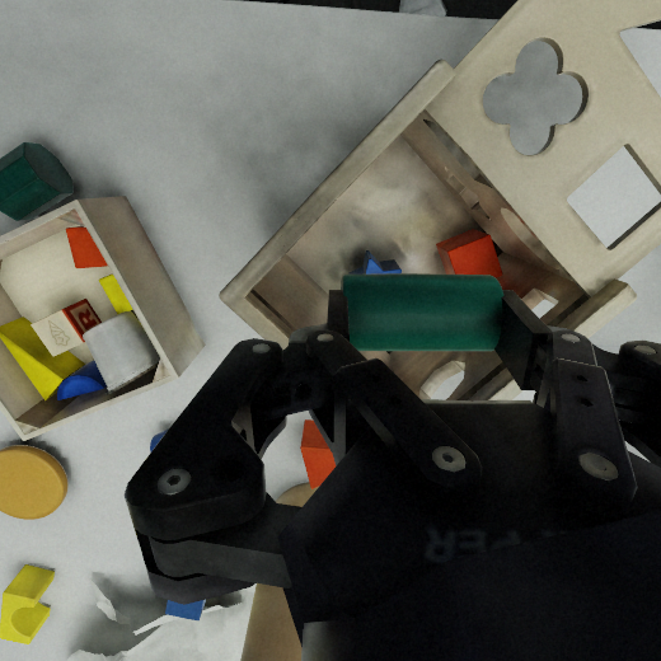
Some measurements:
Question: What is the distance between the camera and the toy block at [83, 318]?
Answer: ~33.0 centimetres

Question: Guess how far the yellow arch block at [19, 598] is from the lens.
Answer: ~41.2 centimetres

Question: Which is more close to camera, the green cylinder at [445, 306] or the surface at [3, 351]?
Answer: The green cylinder at [445, 306]

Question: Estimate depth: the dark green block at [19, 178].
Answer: ~28.0 centimetres

